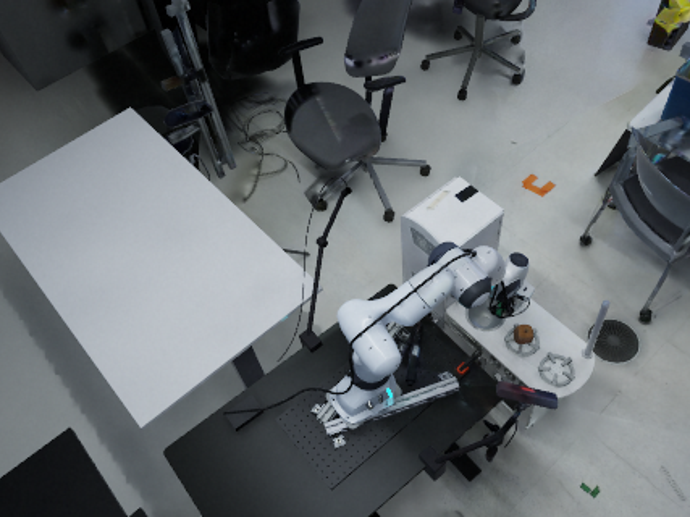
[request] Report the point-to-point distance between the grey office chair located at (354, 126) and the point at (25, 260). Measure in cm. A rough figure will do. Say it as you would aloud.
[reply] One hundred sixty-two centimetres.
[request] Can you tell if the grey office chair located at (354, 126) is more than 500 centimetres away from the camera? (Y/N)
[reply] N.
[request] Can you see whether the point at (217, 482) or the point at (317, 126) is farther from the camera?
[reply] The point at (317, 126).
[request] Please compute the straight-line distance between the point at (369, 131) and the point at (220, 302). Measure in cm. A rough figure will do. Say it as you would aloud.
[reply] One hundred twenty-seven centimetres.
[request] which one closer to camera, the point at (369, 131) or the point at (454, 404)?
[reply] The point at (454, 404).
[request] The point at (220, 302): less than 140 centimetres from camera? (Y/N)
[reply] N.
